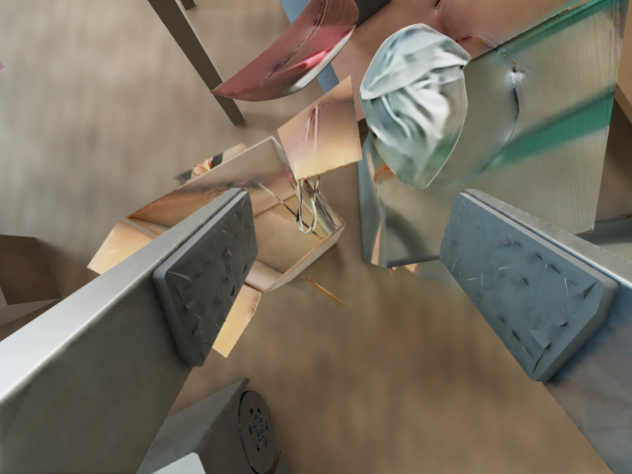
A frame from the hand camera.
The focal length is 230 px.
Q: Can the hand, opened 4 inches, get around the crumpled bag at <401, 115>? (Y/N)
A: N
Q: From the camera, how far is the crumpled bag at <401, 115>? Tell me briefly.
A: About 12 inches from the camera.
